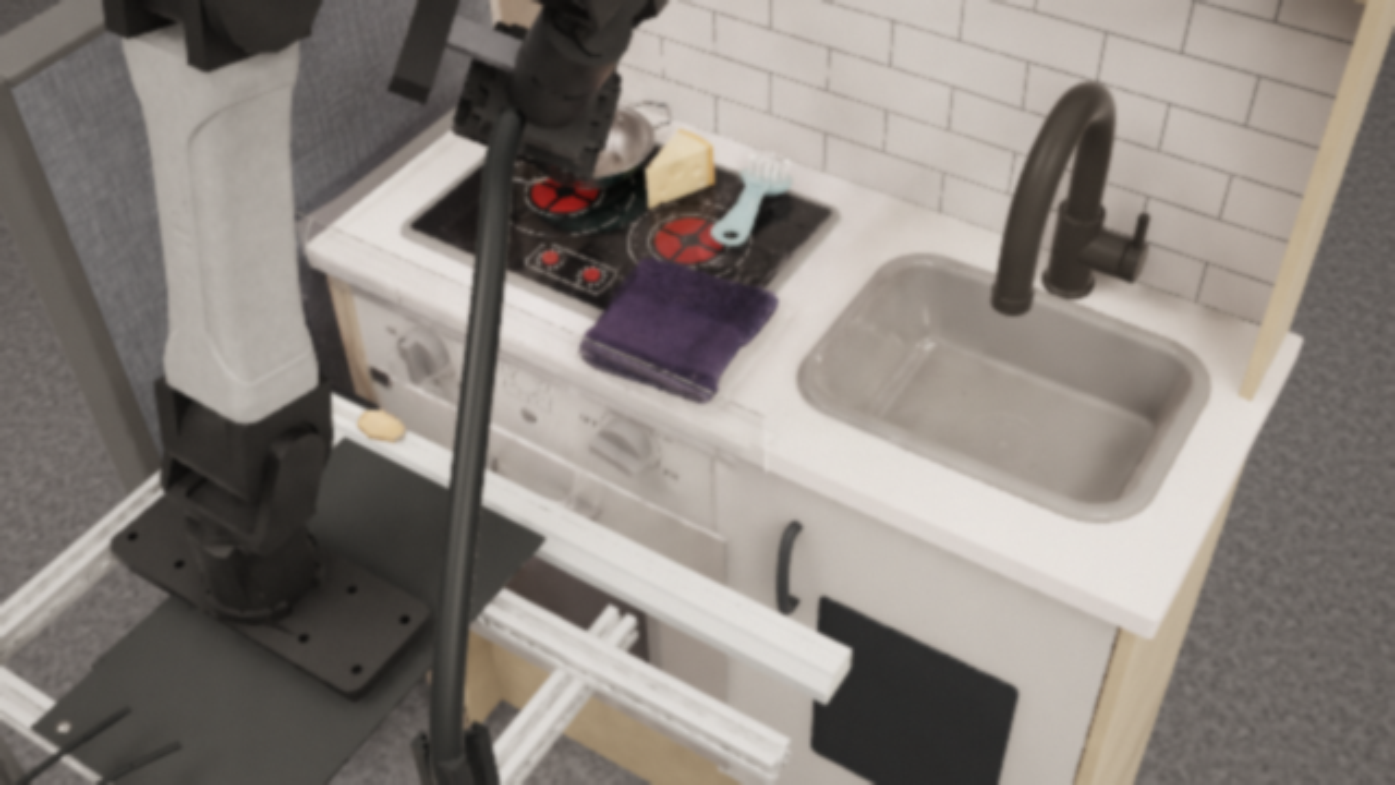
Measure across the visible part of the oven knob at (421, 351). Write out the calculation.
True size ≈ 4.0 cm
Opposite edges: (409, 328), (434, 376)
Size in pixels = √((434 - 409)² + (376 - 328)²) = 54 px
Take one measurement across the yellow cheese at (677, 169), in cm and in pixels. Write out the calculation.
True size ≈ 4.2 cm
Opposite edges: (667, 141), (687, 193)
Size in pixels = √((687 - 667)² + (193 - 141)²) = 56 px
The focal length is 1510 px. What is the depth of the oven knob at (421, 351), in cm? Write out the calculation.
Distance = focal length · true size / size in pixels = 1510 · 4.0 / 54 = 111.9 cm
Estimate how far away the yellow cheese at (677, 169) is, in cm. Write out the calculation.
Distance = focal length · true size / size in pixels = 1510 · 4.2 / 56 = 113.2 cm
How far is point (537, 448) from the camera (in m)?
1.131
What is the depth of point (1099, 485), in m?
1.024
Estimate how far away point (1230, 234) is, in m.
1.008
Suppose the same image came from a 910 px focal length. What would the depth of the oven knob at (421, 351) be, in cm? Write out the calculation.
Distance = focal length · true size / size in pixels = 910 · 4.0 / 54 = 67.4 cm
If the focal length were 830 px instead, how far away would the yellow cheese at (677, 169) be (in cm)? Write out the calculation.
Distance = focal length · true size / size in pixels = 830 · 4.2 / 56 = 62.2 cm
